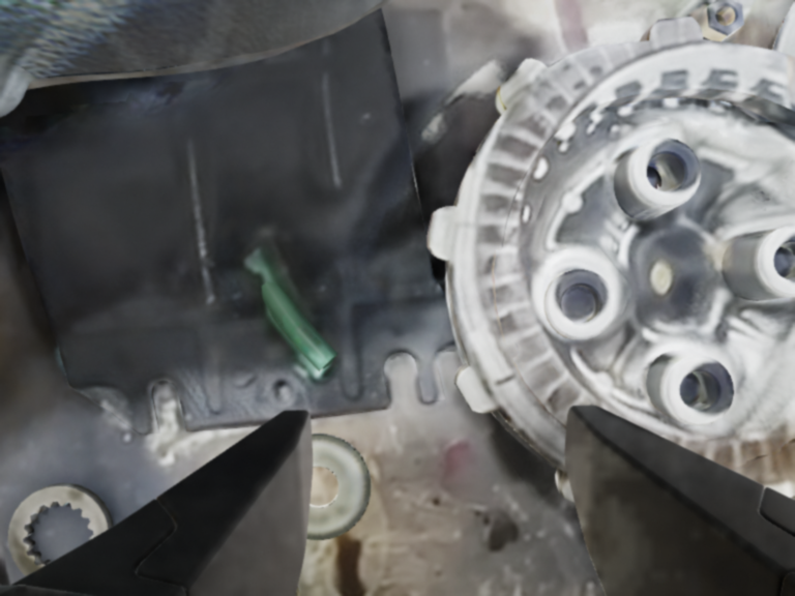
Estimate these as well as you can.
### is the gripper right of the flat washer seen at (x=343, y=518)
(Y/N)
Y

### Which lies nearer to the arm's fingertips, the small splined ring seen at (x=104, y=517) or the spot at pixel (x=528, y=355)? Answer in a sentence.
Of the small splined ring seen at (x=104, y=517) and the spot at pixel (x=528, y=355), the one closer to the gripper's fingertips is the spot at pixel (x=528, y=355).

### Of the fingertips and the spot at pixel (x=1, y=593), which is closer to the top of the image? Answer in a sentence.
The fingertips are nearer the top of the image than the spot at pixel (x=1, y=593).

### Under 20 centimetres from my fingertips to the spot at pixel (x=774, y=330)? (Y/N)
Y

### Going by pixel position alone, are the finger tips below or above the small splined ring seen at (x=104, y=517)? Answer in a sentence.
In the camera image, the finger tips are above the small splined ring seen at (x=104, y=517).

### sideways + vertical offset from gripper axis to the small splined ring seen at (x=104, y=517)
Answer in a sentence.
The in-plane displacement from the gripper axis to the small splined ring seen at (x=104, y=517) amounts to 8.6 centimetres left and 6.2 centimetres down.

